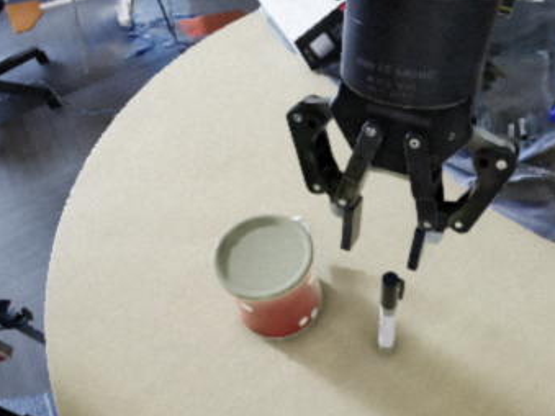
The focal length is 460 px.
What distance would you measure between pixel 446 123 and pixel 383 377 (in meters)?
0.28

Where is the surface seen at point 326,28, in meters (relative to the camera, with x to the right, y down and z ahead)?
(0.076, -0.260, 0.694)

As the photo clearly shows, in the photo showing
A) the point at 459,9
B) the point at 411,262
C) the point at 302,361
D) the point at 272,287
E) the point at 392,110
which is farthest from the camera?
the point at 302,361

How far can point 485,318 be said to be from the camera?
1.452 feet

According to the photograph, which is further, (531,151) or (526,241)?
(531,151)

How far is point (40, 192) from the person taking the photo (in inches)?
68.56

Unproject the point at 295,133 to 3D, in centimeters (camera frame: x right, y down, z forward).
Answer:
(1.3, -4.6, 29.3)

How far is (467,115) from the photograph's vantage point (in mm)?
238

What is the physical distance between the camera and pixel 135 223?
604 millimetres

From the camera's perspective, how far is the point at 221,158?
0.65 metres

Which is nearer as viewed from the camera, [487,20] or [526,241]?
[487,20]

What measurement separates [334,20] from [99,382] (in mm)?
561

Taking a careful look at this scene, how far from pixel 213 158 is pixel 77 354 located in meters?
0.30

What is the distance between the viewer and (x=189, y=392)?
0.45 metres

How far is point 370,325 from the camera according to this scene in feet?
1.51

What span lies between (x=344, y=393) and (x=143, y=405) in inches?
7.76

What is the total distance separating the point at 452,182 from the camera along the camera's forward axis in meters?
0.56

